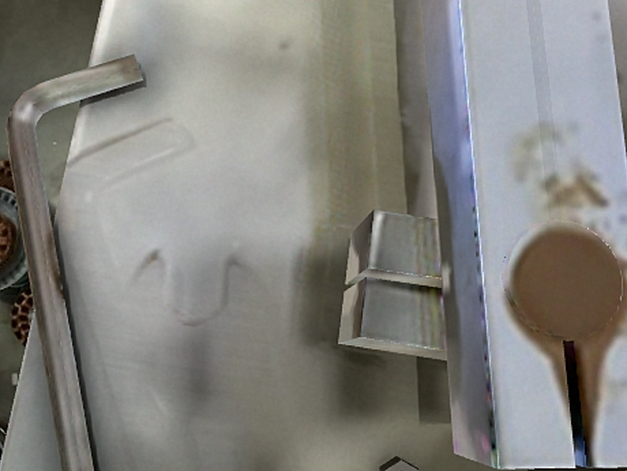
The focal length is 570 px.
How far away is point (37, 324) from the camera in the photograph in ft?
0.445

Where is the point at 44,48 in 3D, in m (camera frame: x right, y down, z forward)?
(-0.487, -0.336, 1.004)

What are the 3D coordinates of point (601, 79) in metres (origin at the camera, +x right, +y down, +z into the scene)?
(0.053, -0.028, 0.117)

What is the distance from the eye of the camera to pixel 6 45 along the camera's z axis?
3.263ft

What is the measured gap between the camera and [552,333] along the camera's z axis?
10.4cm

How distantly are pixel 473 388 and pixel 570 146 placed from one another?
0.156 ft

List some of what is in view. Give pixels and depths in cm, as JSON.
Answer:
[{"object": "white metal bar", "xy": [590, 317], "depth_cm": 10.6}, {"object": "large allen key", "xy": [79, 88], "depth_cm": 14.8}]

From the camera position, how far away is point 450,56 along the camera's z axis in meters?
0.121

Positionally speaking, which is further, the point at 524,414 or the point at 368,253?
the point at 368,253

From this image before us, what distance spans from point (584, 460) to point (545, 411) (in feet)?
0.034

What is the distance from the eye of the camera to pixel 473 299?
0.109m

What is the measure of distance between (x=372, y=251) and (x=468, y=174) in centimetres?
2.5

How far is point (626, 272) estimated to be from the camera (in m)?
0.109

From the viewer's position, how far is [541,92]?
0.378 ft

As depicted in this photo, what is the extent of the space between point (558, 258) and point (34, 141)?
0.415 feet

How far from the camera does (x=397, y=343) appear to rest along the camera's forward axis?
120 mm
